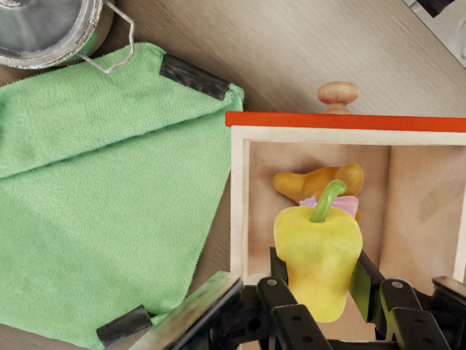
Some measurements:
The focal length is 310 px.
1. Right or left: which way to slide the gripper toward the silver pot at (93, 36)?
left
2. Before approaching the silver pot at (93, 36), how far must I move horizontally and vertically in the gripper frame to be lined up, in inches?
5 to the left / 5 up
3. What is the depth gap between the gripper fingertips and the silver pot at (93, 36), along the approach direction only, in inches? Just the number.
2
